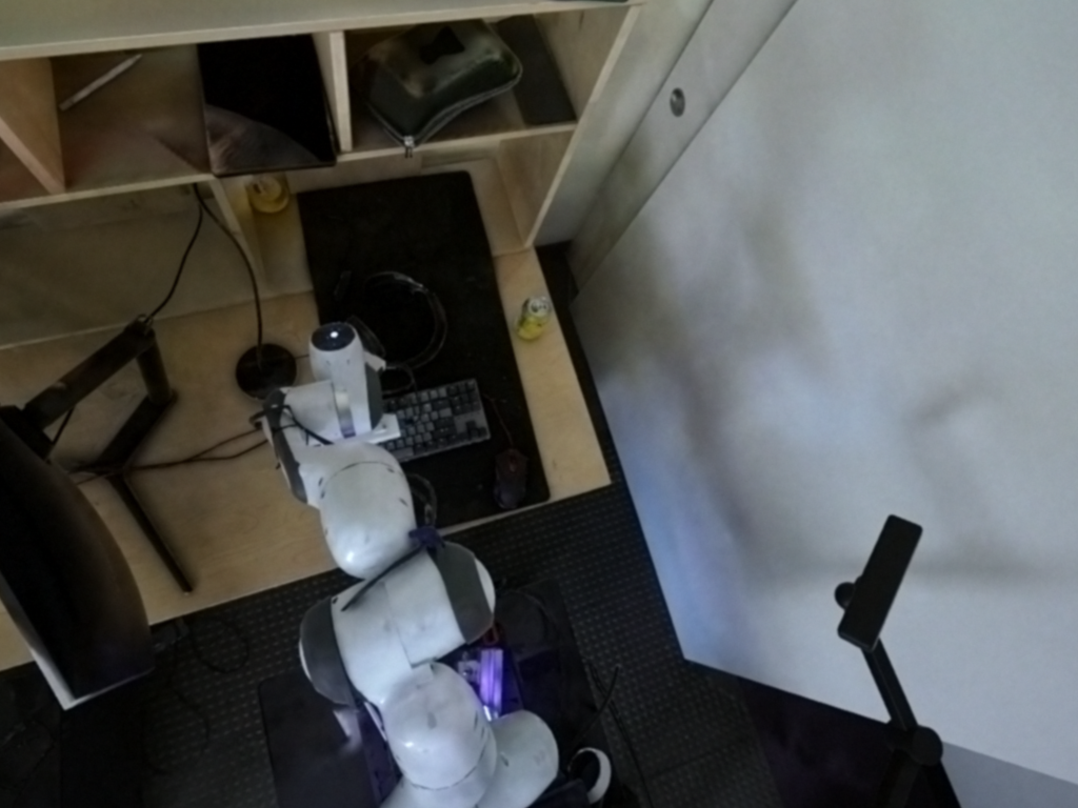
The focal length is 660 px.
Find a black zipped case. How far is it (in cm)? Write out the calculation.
Location: (419, 74)
Endpoints: (372, 115), (493, 30)
Apparent size = √((493 − 372)² + (115 − 30)²) = 148 px
Actual size ≈ 22.5 cm
Depth = focal length × actual size / apparent size = 660 × 22.5 / 148 = 100.3 cm
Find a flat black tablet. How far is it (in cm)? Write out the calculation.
Location: (259, 118)
Endpoints: (204, 112), (326, 97)
Apparent size = √((326 − 204)² + (112 − 97)²) = 123 px
Actual size ≈ 17.8 cm
Depth = focal length × actual size / apparent size = 660 × 17.8 / 123 = 95.5 cm
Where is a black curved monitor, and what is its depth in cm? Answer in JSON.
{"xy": [48, 563], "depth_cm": 76.0}
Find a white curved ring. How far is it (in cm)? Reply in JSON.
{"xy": [591, 773], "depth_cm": 121.8}
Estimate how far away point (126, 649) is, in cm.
89.8
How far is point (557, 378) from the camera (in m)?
1.492
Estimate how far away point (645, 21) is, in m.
1.370
